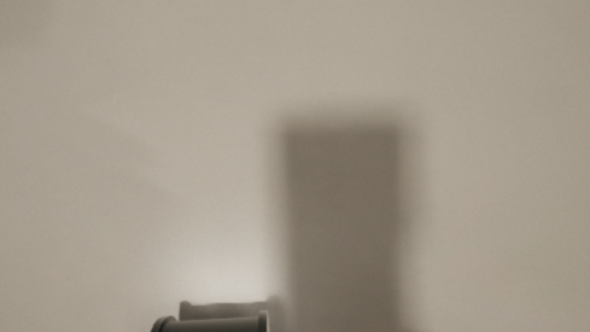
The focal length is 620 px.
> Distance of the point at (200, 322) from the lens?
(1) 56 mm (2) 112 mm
(2)
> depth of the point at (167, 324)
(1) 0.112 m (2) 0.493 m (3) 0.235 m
(1)
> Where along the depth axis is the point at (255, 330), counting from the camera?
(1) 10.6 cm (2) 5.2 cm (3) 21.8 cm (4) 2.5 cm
(1)
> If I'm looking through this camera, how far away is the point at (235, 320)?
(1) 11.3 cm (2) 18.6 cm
(1)
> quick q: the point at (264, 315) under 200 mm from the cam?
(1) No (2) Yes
(2)
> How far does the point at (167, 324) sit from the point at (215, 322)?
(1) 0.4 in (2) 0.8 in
(1)
